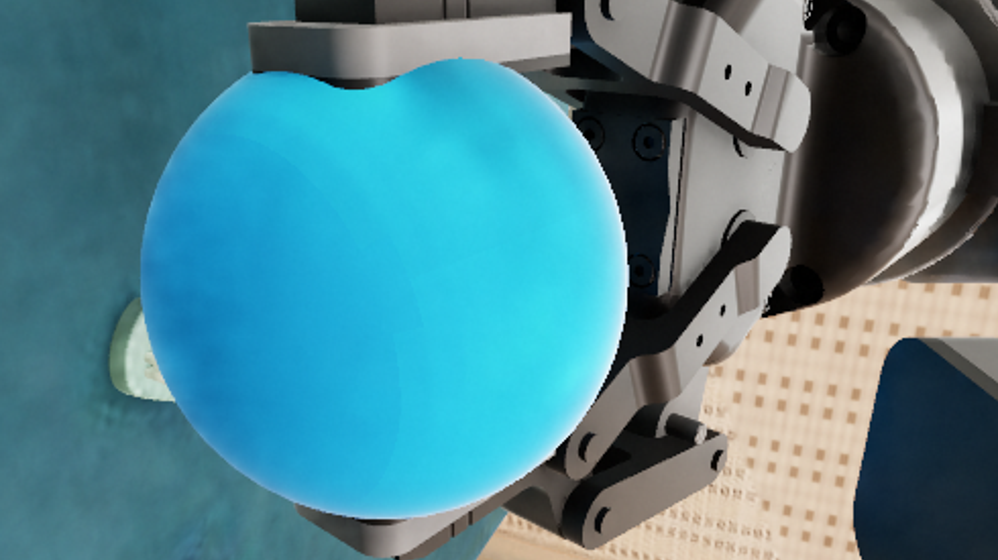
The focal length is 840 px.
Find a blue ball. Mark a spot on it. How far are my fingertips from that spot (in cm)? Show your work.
Where the fingertips would meet: pixel (380, 404), depth ≈ 7.8 cm
Blue ball: pixel (477, 275), depth ≈ 8.4 cm
Forward = object depth − fingertip depth = 8.4 − 7.8 = 0.6 cm
Right of the fingertips ≈ 0.9 cm
Down from the fingertips ≈ -1.2 cm
Straight-line distance = √(forward² + right² + down²) = √(0.6² + 0.9² + (-1.2)²) = 1.6 cm
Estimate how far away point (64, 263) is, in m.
0.264
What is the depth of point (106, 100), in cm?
27.0
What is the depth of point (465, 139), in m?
0.087
